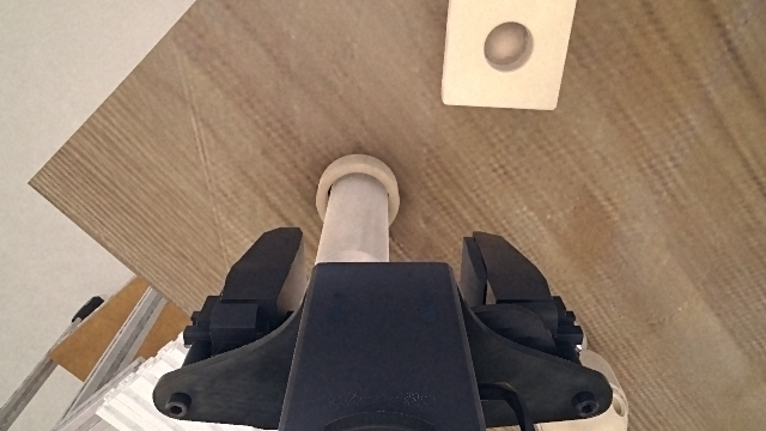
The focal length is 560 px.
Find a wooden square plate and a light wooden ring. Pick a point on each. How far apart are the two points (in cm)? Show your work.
Wooden square plate: pixel (466, 22), depth ≈ 19.8 cm
Light wooden ring: pixel (342, 167), depth ≈ 27.3 cm
Difference across the image ≈ 6.6 cm
Depth difference = 27.3 − 19.8 = 7.5 cm
Distance = √(difference across the image² + depth difference²) = √(6.6² + 7.5²) = 10.0 cm
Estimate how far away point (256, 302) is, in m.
0.140
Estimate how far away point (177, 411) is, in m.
0.127
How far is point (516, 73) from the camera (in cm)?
20.6
